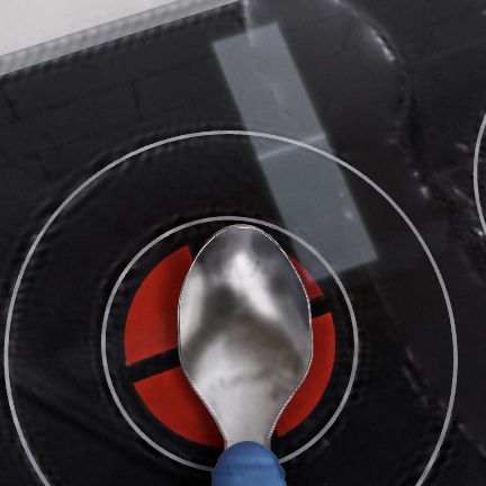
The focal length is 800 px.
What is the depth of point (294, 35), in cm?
21.3
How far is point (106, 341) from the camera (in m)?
0.191
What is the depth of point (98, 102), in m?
0.208
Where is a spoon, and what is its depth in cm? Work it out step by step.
Pixel: (219, 349)
Endpoints: (179, 354), (312, 354)
Apparent size = 312 - 179 = 133 px
Physical size ≈ 3.1 cm
Depth = focal length · physical size / apparent size = 800 · 3.1 / 133 = 18.6 cm
